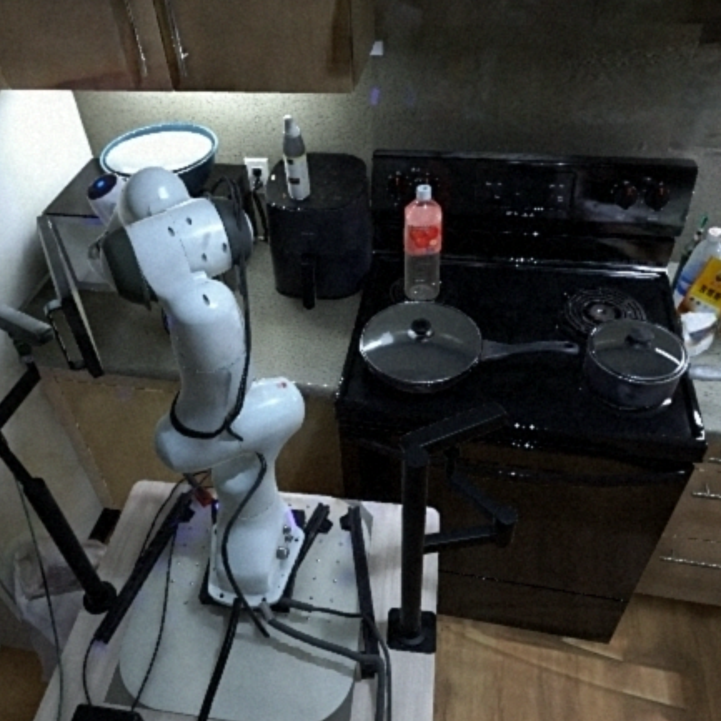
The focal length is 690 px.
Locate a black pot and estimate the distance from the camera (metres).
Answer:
[606, 380], 1.461 metres

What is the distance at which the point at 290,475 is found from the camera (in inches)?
77.33

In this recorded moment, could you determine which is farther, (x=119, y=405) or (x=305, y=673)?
(x=119, y=405)

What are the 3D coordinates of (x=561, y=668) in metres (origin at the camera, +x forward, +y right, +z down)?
(2.020, 0.561, 0.863)

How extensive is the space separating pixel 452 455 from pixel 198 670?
2.000 feet

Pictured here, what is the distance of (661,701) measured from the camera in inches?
77.05

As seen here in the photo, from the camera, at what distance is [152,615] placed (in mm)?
1306

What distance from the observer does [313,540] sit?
1410 millimetres

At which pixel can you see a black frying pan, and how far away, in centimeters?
(565,347), 149.9 centimeters

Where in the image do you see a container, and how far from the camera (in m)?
(297, 167), 1.623 m

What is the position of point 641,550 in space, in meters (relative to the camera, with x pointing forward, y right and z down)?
(1.689, 0.656, 0.443)

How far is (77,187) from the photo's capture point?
180.6 cm

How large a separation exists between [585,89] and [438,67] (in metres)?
0.346

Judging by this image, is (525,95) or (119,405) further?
(119,405)

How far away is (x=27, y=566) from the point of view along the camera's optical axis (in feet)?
6.153

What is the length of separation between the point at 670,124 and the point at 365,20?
30.13 inches

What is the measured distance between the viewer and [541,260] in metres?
1.843

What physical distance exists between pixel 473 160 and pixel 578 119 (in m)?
0.269

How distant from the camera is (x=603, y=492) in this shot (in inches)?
61.40

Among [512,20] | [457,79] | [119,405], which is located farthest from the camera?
[119,405]
